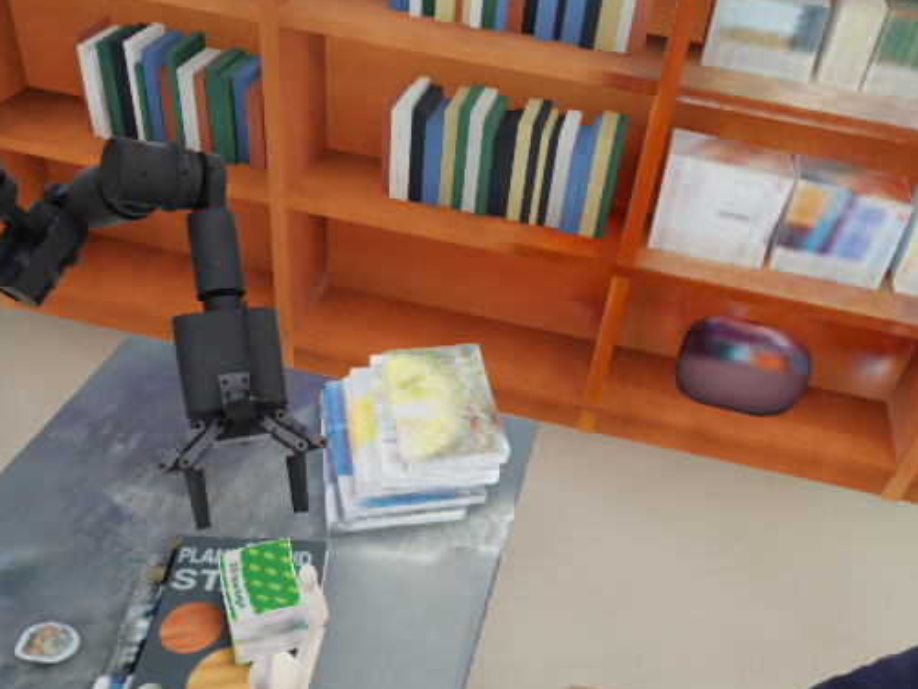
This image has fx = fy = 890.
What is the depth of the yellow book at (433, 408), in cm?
113.0
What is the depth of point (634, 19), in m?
1.76
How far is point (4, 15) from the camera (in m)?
2.18
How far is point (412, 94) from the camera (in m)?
1.98
